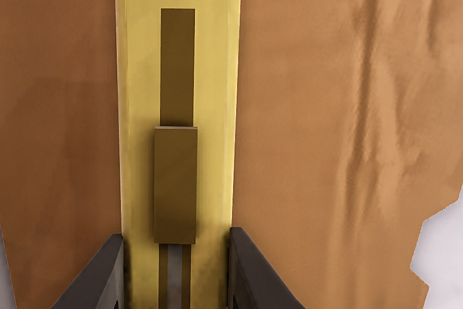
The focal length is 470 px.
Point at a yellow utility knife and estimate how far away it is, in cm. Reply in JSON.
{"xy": [171, 105], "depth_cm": 10.1}
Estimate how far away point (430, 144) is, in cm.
13.5
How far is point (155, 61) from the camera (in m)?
0.101
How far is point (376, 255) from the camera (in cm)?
13.9
